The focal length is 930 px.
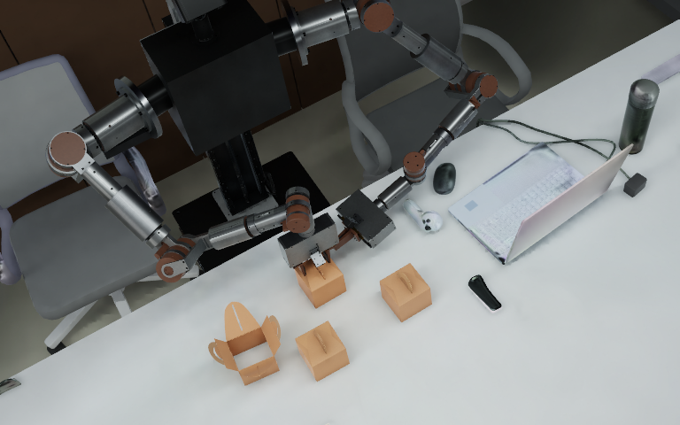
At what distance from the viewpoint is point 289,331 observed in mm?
2441

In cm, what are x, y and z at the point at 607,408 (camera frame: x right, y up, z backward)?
(63.4, -46.4, -220.9)

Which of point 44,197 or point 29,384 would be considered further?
point 44,197

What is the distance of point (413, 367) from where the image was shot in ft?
7.666

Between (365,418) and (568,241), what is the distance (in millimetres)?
730

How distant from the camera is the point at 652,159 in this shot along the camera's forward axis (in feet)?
8.584

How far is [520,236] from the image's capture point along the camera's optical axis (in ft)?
7.624

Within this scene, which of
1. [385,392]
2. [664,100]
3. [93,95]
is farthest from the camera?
[93,95]

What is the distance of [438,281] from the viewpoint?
247.4cm

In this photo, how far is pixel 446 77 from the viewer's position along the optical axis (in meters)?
2.490

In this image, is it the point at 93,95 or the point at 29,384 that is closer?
the point at 29,384

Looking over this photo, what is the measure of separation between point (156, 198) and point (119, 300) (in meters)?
0.493

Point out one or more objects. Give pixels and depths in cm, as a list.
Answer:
- black block (636, 183): 253.2 cm
- brown paper box (235, 336): 235.7 cm
- silver laptop (526, 203): 256.0 cm
- dark drink bottle (641, 120): 252.3 cm

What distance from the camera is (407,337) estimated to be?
238.7 centimetres

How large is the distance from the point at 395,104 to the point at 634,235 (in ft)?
3.521

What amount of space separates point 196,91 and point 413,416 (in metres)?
0.950

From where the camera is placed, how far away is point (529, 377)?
228.1cm

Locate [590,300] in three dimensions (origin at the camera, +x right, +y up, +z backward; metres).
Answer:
(0.639, -0.225, -2.383)
